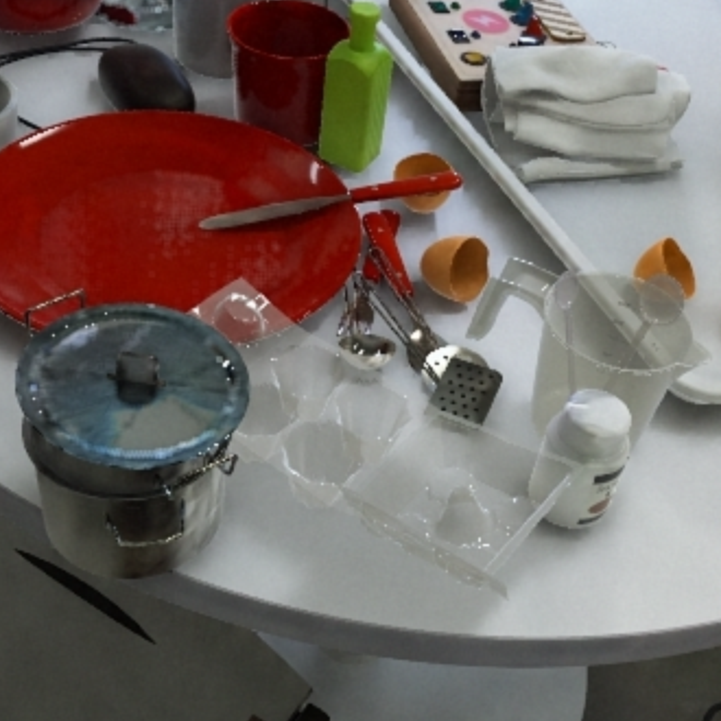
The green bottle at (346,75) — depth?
0.754 meters
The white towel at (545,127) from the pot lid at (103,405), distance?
0.452 meters
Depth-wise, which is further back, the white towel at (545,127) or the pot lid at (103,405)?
The white towel
